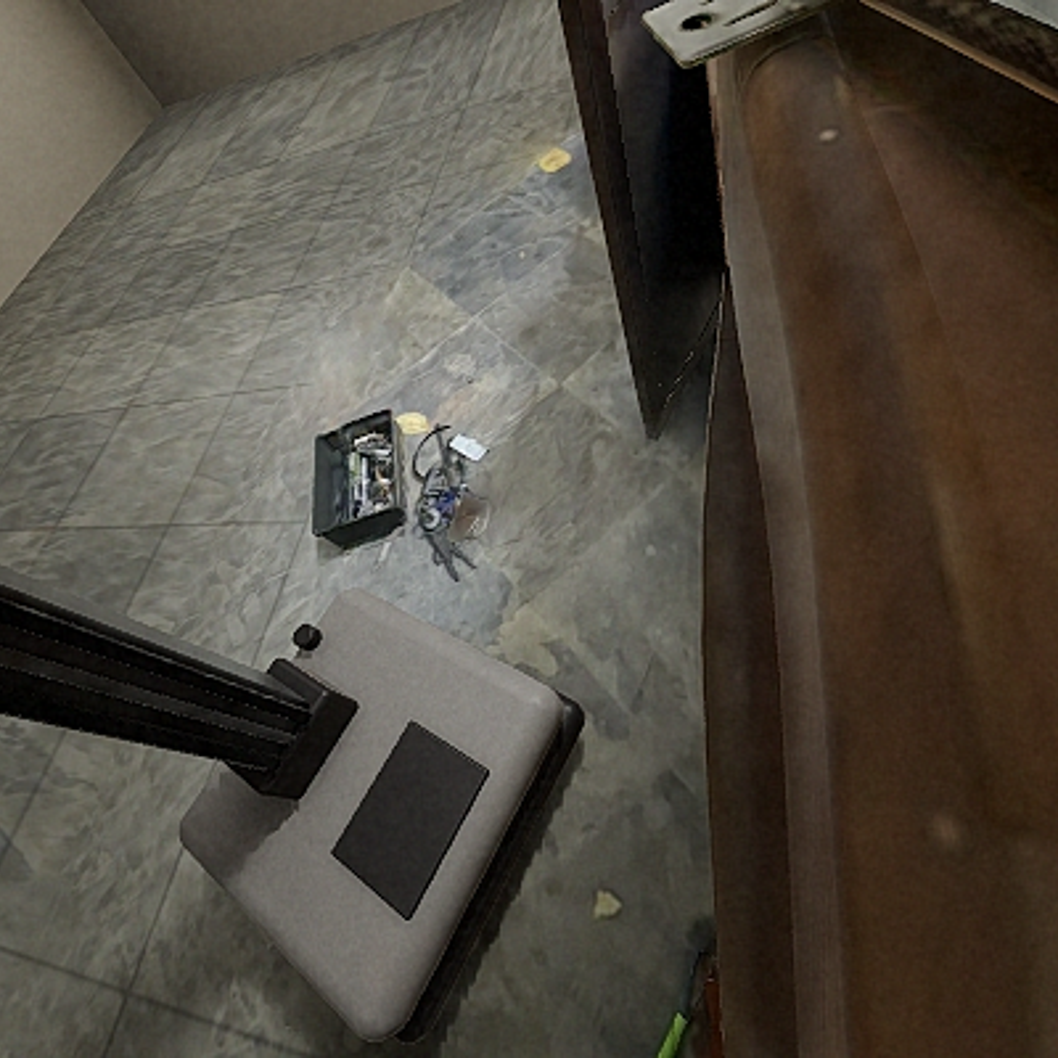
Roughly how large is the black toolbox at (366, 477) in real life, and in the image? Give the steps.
True span ≈ 22.9 cm
Edges: (312, 481), (407, 474)
Apparent span = √((407 − 312)² + (481 − 474)²) = 95 px
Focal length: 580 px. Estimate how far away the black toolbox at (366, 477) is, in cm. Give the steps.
Distance from the camera = focal length × true span ÷ apparent span = 580 × 22.9 ÷ 95 = 139.8 cm
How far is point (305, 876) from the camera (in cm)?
79.7
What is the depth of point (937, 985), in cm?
7.1
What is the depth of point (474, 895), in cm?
80.2
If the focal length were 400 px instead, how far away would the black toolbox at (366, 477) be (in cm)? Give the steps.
Distance from the camera = focal length × true span ÷ apparent span = 400 × 22.9 ÷ 95 = 96.4 cm
